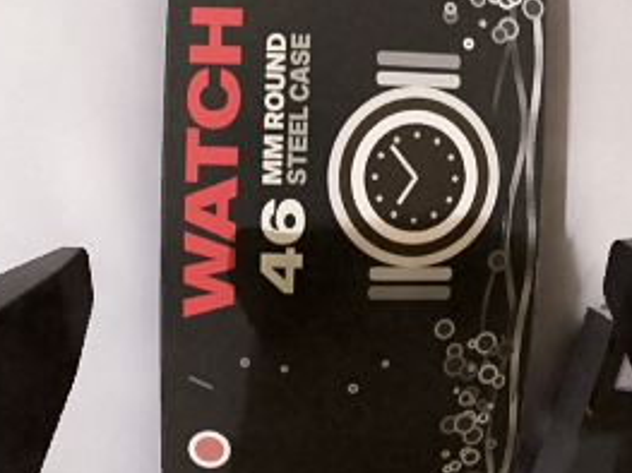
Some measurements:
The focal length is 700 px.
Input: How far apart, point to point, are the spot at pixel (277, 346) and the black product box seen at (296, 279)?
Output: 0.6 inches.
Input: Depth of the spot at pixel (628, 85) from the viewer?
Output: 6.4 inches.
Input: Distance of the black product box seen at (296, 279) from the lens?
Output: 5.7 inches.
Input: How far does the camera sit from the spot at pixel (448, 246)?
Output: 5.8 inches.
